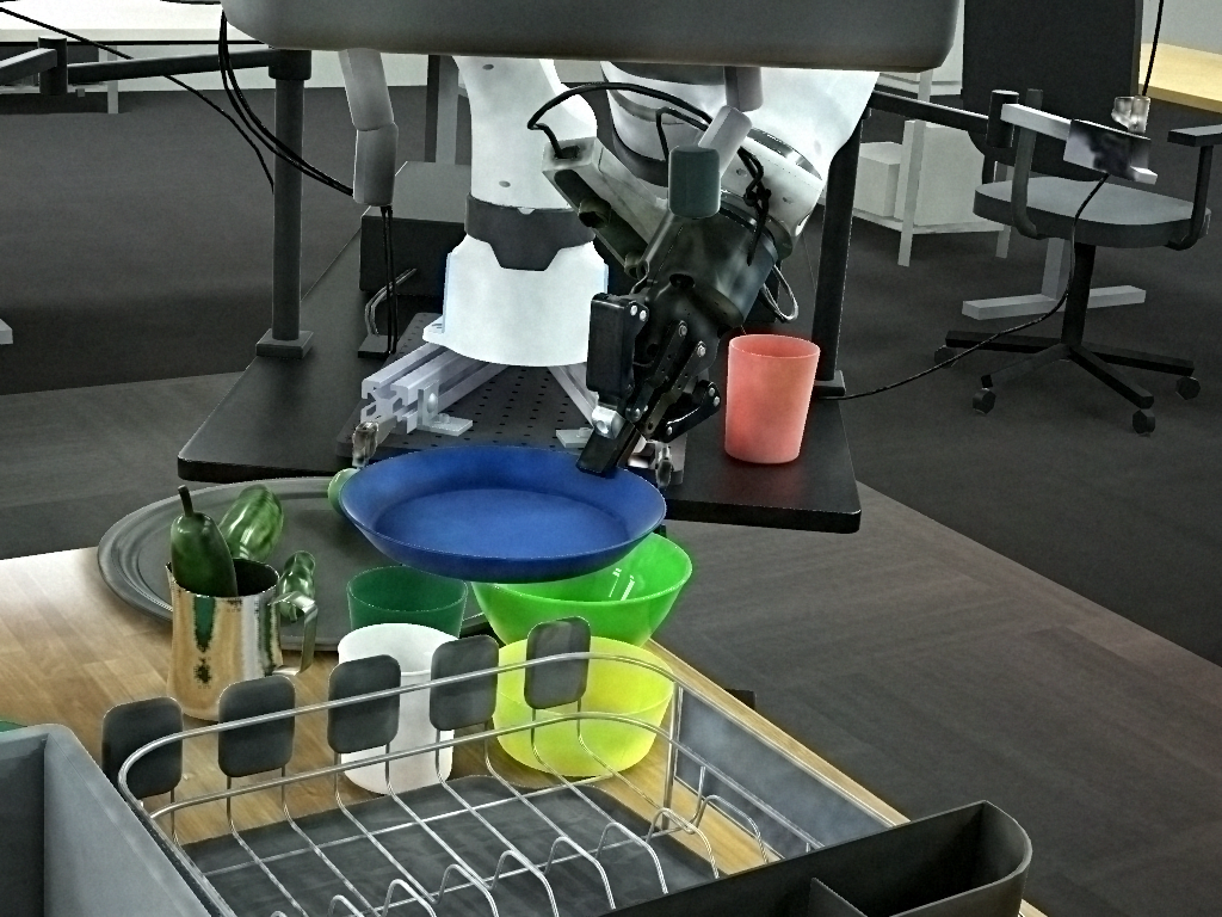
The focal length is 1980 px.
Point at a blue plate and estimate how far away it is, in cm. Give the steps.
Position in the image: (504, 510)
Endpoints: (345, 514), (665, 514)
Apparent size = 665 - 345 = 320 px
True size ≈ 18.2 cm
Depth = focal length * true size / apparent size = 1980 * 18.2 / 320 = 112.6 cm
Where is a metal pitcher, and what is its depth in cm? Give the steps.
Position in the image: (238, 625)
Endpoints: (173, 639), (314, 638)
Apparent size = sqrt((314 - 173)^2 + (639 - 638)^2) = 141 px
True size ≈ 9.0 cm
Depth = focal length * true size / apparent size = 1980 * 9.0 / 141 = 126.4 cm
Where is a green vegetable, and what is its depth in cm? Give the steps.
Position in the image: (201, 576)
Endpoints: (170, 545), (224, 539)
Apparent size = sqrt((224 - 170)^2 + (545 - 539)^2) = 54 px
True size ≈ 3.3 cm
Depth = focal length * true size / apparent size = 1980 * 3.3 / 54 = 121.0 cm
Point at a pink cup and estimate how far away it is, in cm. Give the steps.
Position in the image: (755, 417)
Endpoints: (726, 396), (808, 402)
Apparent size = sqrt((808 - 726)^2 + (402 - 396)^2) = 82 px
True size ≈ 7.4 cm
Depth = focal length * true size / apparent size = 1980 * 7.4 / 82 = 178.7 cm
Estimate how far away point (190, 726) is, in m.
1.24
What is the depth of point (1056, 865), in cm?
265.9
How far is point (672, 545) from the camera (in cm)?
140.3
